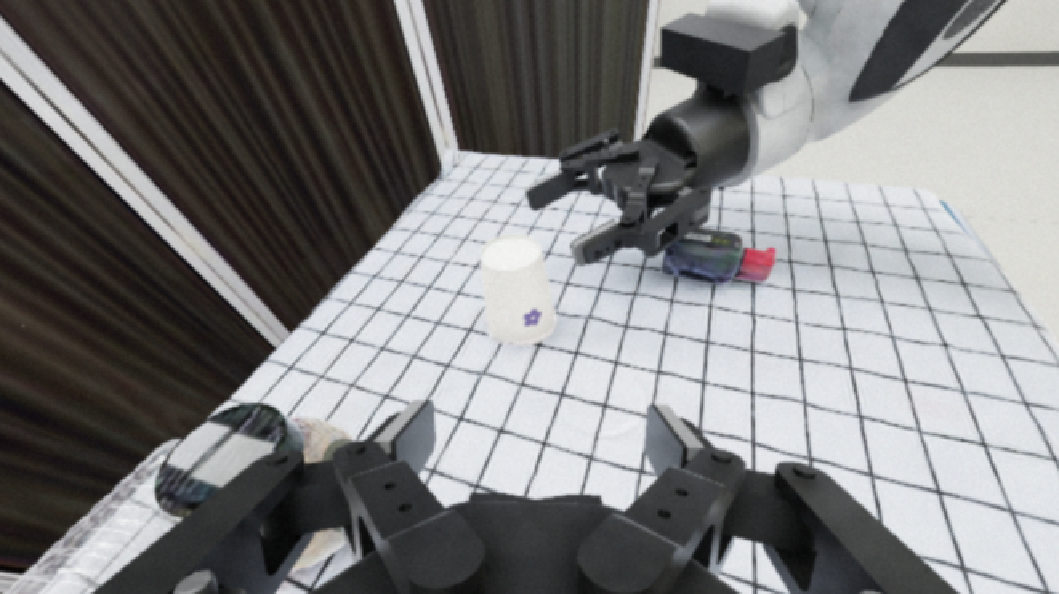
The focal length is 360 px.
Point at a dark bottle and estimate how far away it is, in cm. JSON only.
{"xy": [716, 266], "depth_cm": 35.5}
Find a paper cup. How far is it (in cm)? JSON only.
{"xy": [499, 255], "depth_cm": 31.0}
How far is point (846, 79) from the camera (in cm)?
25.4
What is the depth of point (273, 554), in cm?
8.9
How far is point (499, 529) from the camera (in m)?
0.073
